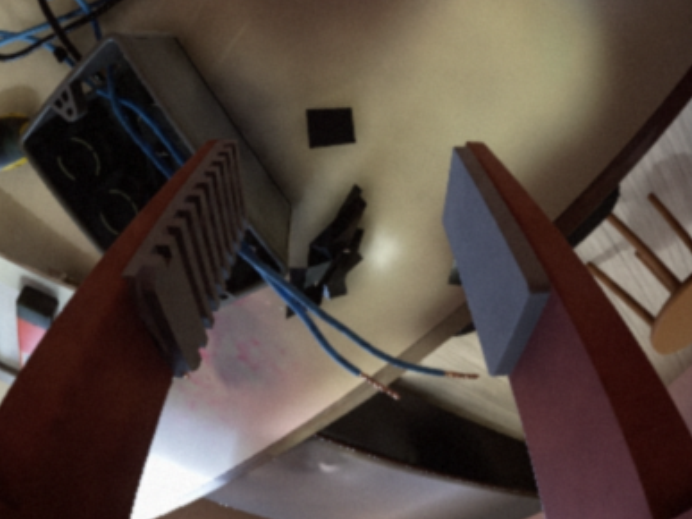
Gripper needs to go left or right to reach the small black tape square @ (x=319, y=135)? Reply in plain English.
To reach the small black tape square @ (x=319, y=135), the hand has to go left.
Would you say point (x=666, y=34) is less than 8.8 centimeters from the gripper's fingertips? Answer yes or no.
no
If the hand keeps moving straight where it points, how far until the fingertips are level with the small black tape square @ (x=319, y=135) in cm? A rough figure will do. Reply in plain English.
Along the gripper's pointing direction, the small black tape square @ (x=319, y=135) lies ahead of the fingertips by 8 centimeters.
